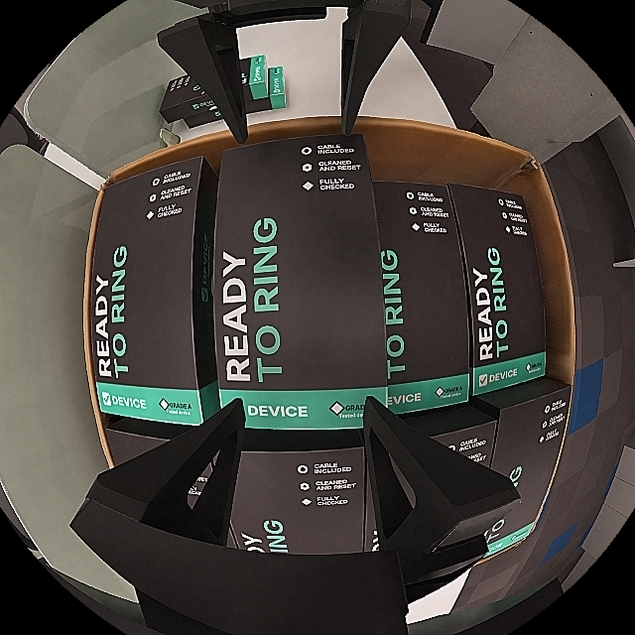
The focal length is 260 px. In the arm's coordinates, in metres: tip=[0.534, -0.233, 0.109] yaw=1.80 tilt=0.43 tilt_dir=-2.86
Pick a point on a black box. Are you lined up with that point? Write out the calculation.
Black box: at (310, 270)
Spot straight below the gripper: (306, 389)
Offset right in the picture ≈ 0.001 m
Offset up in the picture ≈ 0.070 m
Picture right, in the arm's axes = (cos(yaw), sin(yaw)) = (cos(1.80), sin(1.80)) = (-0.227, 0.974)
Picture up, in the arm's axes = (-sin(yaw), cos(yaw)) = (-0.974, -0.227)
Move = offset right × picture right + offset up × picture up = 0.001 × (-0.227, 0.974) + 0.070 × (-0.974, -0.227) = (-0.068, -0.015) m
Target = tip + move = (0.534, -0.233) + (-0.068, -0.015) = (0.466, -0.248) m
Distance to move = √((-0.068)² + (-0.015)²) = 0.070 m
Lined up (within 0.02 m)? 0.070 ≥ 0.02, so no
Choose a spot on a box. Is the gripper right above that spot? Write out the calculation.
Box: at (493, 289)
Spot straight below the gripper: (306, 389)
Offset right in the picture ≈ 0.165 m
Offset up in the picture ≈ 0.071 m
Picture right, in the arm's axes = (cos(yaw), sin(yaw)) = (cos(1.80), sin(1.80)) = (-0.227, 0.974)
Picture up, in the arm's axes = (-sin(yaw), cos(yaw)) = (-0.974, -0.227)
Move = offset right × picture right + offset up × picture up = 0.165 × (-0.227, 0.974) + 0.071 × (-0.974, -0.227) = (-0.107, 0.145) m
Target = tip + move = (0.534, -0.233) + (-0.107, 0.145) = (0.427, -0.088) m
Distance to move = √((-0.107)² + 0.145²) = 0.180 m
Lined up (within 0.02 m)? 0.180 ≥ 0.02, so no
